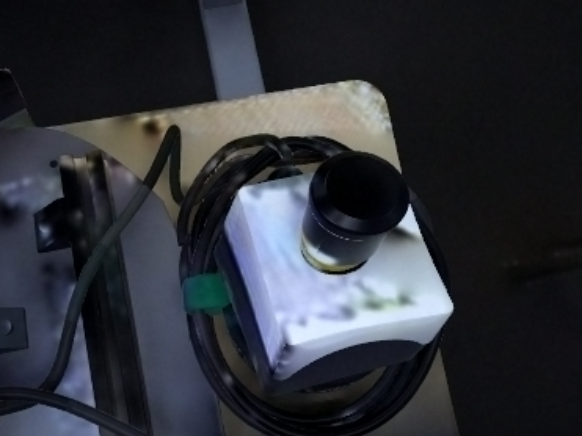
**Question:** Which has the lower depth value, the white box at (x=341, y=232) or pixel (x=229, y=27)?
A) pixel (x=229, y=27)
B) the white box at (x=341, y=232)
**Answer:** B) the white box at (x=341, y=232)

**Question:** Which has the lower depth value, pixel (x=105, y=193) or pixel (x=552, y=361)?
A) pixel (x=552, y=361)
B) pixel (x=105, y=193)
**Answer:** B) pixel (x=105, y=193)

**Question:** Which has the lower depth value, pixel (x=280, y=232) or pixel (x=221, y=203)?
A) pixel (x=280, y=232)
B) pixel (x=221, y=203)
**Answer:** A) pixel (x=280, y=232)

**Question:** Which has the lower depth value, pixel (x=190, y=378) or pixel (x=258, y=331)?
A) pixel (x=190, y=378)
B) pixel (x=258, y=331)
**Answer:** B) pixel (x=258, y=331)

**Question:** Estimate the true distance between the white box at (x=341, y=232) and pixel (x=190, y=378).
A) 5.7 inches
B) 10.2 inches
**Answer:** A) 5.7 inches

